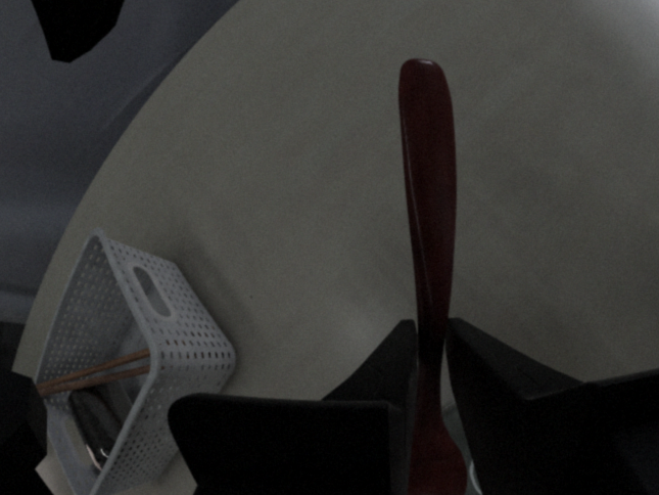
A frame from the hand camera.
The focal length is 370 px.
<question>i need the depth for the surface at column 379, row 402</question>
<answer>Roughly 38 mm from the viewpoint.</answer>
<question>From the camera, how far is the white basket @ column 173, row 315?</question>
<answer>That's 249 mm.</answer>
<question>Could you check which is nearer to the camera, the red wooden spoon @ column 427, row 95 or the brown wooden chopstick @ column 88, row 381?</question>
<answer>Closer: the red wooden spoon</answer>
